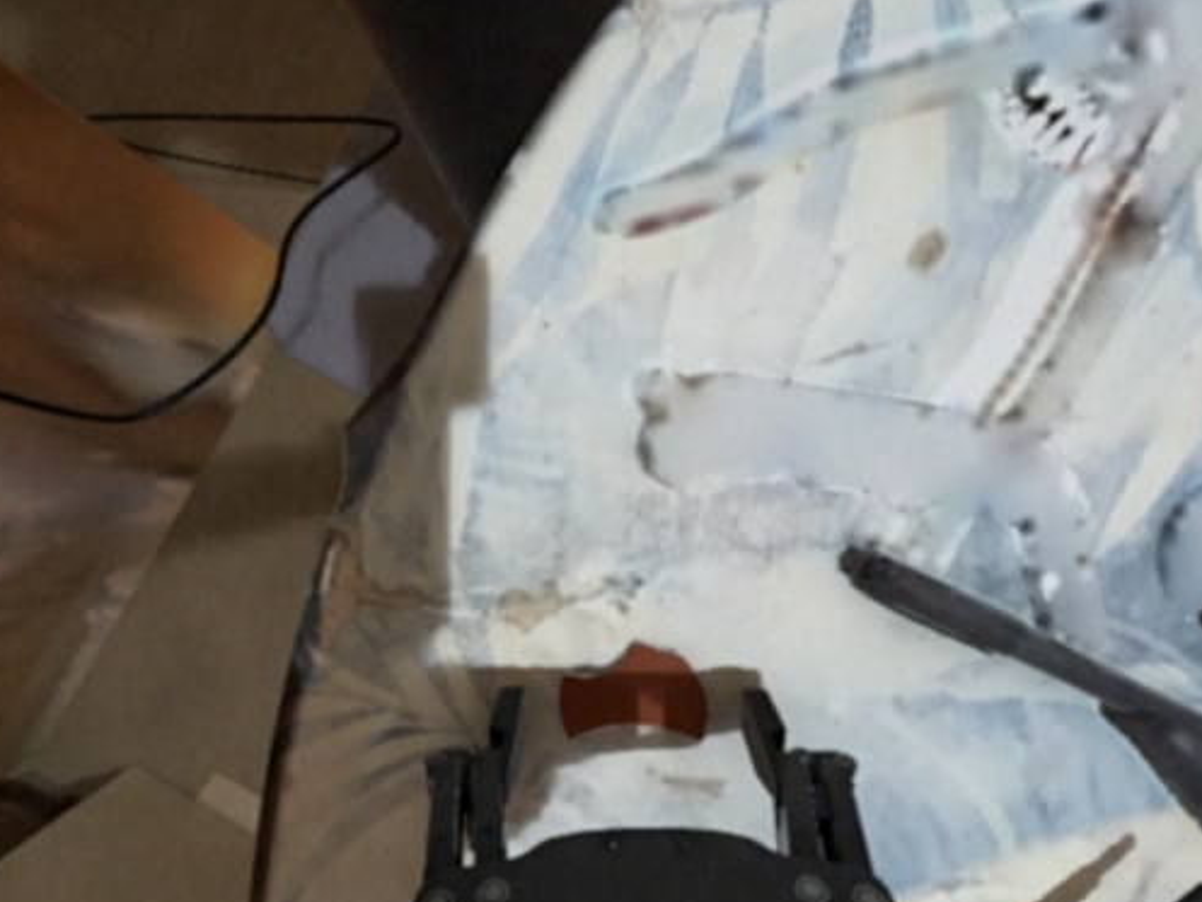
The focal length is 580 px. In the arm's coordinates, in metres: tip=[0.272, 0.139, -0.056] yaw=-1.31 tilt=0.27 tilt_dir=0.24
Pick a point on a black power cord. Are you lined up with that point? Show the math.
Black power cord: at (269, 305)
Spot straight below the gripper: (632, 700)
Offset right in the image ≈ -0.224 m
Offset up in the image ≈ 0.176 m
Image right, in the arm's axes = (cos(yaw), sin(yaw)) = (cos(-1.31), sin(-1.31)) = (0.258, -0.966)
Image up, in the arm's axes = (-sin(yaw), cos(yaw)) = (0.966, 0.258)
Move = offset right * image right + offset up * image up = -0.224 * (0.258, -0.966) + 0.176 * (0.966, 0.258) = (0.112, 0.262) m
Goal = tip + move = (0.272, 0.139) + (0.112, 0.262) = (0.384, 0.401) m
Distance to move = sqrt(0.112^2 + 0.262^2) = 0.285 m
Lined up (within 0.02 m)? 0.285 >= 0.02, so no
